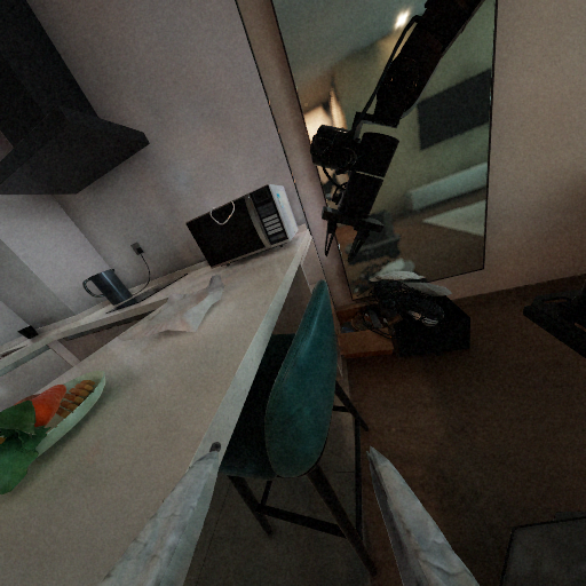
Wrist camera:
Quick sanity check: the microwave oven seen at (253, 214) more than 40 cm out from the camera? Yes
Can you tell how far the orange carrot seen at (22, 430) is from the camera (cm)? 22.9 cm
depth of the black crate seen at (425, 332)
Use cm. 106.0 cm
